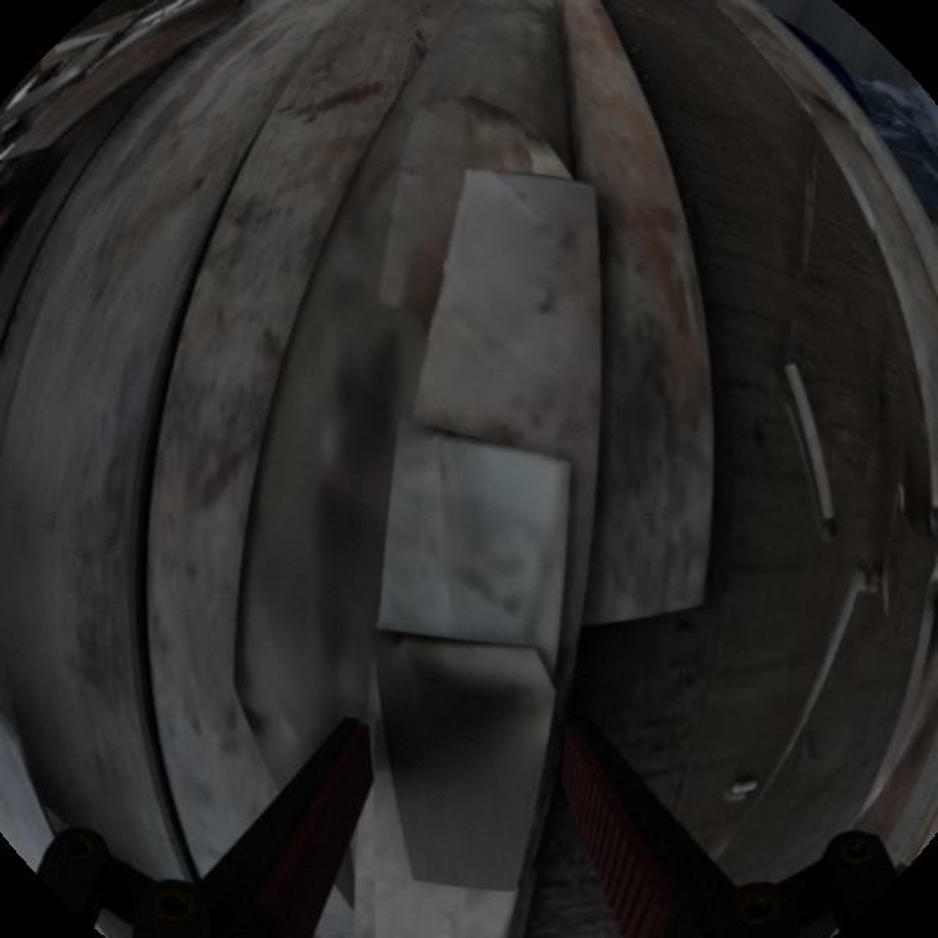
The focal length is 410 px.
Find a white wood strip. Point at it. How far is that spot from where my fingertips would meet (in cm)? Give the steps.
Where the fingertips would meet: at (467, 754), depth ≈ 9.8 cm
White wood strip: at (490, 581), depth ≈ 10.6 cm
Forward = object depth - fingertip depth = 10.6 - 9.8 = 0.8 cm
Right of the fingertips ≈ 0.6 cm
Down from the fingertips ≈ -5.2 cm
Distance = √(forward² + right² + down²) = √(0.8² + 0.6² + (-5.2)²) = 5.3 cm
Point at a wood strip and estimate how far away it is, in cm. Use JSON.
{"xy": [532, 229], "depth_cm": 12.2}
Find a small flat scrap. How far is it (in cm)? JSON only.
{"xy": [459, 786], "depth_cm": 9.6}
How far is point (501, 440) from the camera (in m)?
0.11
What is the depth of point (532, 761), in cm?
9.7
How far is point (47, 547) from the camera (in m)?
0.12
